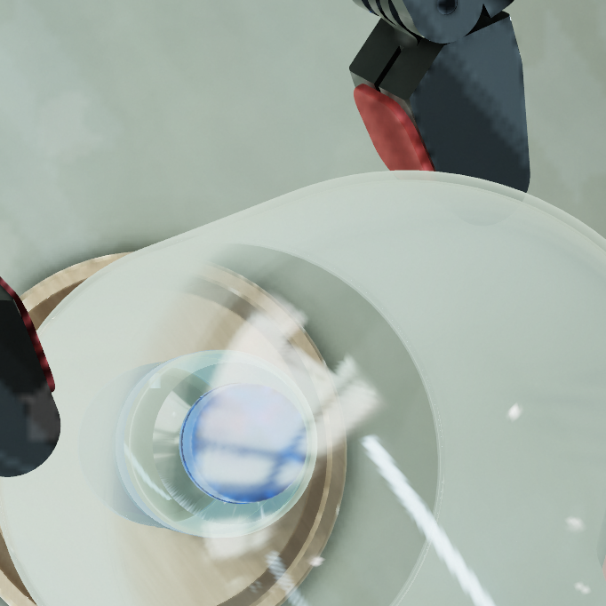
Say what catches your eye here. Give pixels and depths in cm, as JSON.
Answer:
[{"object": "clear dome cover", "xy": [514, 523], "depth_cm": 48.2}]

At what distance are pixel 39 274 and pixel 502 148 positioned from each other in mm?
393

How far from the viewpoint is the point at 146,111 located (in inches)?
39.02

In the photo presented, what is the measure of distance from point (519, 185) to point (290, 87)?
1.278 feet

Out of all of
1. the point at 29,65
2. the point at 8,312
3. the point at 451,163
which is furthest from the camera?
the point at 29,65

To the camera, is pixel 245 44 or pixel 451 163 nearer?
pixel 451 163

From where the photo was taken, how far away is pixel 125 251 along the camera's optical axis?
985 mm

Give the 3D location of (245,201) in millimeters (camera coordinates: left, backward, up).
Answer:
(25, -998, 44)

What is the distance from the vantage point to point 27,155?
0.98m

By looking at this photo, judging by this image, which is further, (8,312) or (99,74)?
(99,74)

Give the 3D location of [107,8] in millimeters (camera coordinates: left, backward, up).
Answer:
(84, -990, 127)

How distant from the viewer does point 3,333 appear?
1.898 feet

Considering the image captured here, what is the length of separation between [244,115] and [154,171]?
47mm

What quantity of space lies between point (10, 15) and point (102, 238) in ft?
0.34

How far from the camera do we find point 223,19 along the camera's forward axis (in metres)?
1.00

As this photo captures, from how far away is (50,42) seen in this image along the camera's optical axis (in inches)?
38.73

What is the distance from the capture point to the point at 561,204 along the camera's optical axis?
1030 millimetres

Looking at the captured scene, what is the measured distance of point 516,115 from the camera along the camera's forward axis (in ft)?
2.03
